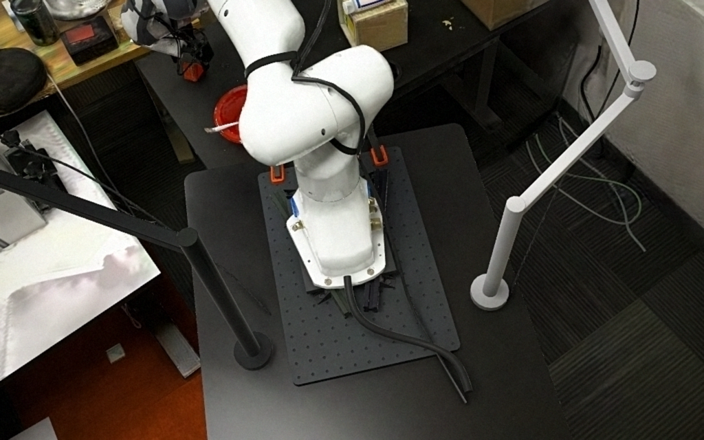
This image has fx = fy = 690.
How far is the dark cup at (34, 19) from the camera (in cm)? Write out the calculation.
Real span ≈ 7.9 cm
Endpoints: (23, 27), (48, 10)
Span in pixels = sqrt((48 - 23)^2 + (27 - 10)^2) = 30 px
Distance from the camera = focal length * real span / span in pixels = 690 * 7.9 / 30 = 181.7 cm
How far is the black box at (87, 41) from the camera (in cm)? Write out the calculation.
Real span ≈ 12.5 cm
Endpoints: (67, 51), (111, 30)
Span in pixels = sqrt((111 - 67)^2 + (51 - 30)^2) = 49 px
Distance from the camera = focal length * real span / span in pixels = 690 * 12.5 / 49 = 176.0 cm
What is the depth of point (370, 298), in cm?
125.9
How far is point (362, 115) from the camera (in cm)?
102.3
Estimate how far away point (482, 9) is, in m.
1.815
